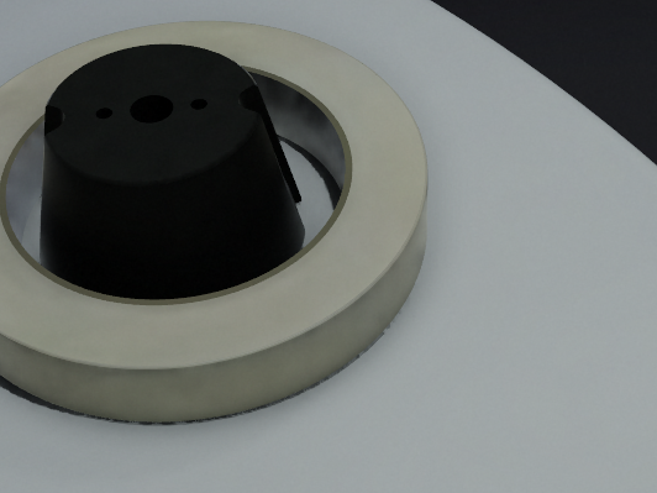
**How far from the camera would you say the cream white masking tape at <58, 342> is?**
0.286 m.

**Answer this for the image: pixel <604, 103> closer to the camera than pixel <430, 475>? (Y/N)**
N

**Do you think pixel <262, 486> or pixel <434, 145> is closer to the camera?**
The nearer one is pixel <262, 486>.

